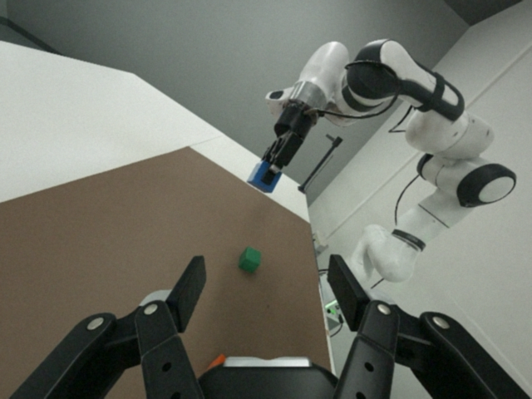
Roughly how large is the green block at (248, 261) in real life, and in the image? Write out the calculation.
Real span ≈ 6.8 cm
Edge pixels: (245, 270), (255, 249)
Span in the image = √((255 - 245)² + (270 - 249)²) = 23 px
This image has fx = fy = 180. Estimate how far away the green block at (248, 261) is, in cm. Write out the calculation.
Distance = focal length · real span / span in the image = 180 · 6.8 / 23 = 53.2 cm
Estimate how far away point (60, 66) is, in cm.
84.4
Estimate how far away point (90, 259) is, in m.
0.349
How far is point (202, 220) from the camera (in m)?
0.595
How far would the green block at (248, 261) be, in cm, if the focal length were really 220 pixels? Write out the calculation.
Distance = focal length · real span / span in the image = 220 · 6.8 / 23 = 65.0 cm
